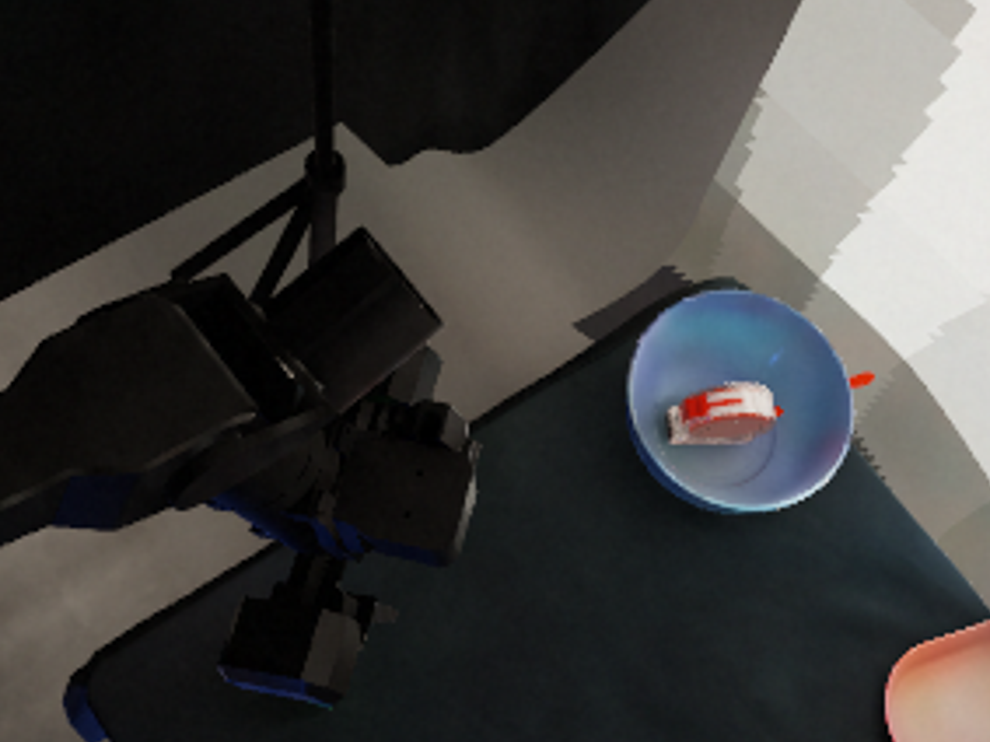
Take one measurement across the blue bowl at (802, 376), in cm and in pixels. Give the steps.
Real span ≈ 14.7 cm
Edges: (626, 402), (853, 402)
Span in the image = 853 − 626 = 227 px
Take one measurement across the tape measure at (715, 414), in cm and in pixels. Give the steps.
Real span ≈ 7.8 cm
Edges: (664, 422), (779, 406)
Span in the image = √((779 − 664)² + (422 − 406)²) = 116 px
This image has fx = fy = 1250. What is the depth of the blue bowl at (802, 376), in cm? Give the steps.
Distance = focal length × real span / span in the image = 1250 × 14.7 / 227 = 80.9 cm
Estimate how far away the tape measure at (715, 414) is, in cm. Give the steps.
Distance = focal length × real span / span in the image = 1250 × 7.8 / 116 = 84.1 cm
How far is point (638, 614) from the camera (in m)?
0.803
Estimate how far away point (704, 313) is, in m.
0.831
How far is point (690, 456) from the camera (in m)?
0.841
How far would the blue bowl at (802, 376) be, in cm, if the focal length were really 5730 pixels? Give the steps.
Distance = focal length × real span / span in the image = 5730 × 14.7 / 227 = 371.1 cm
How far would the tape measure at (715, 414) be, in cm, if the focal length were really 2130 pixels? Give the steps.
Distance = focal length × real span / span in the image = 2130 × 7.8 / 116 = 143.2 cm
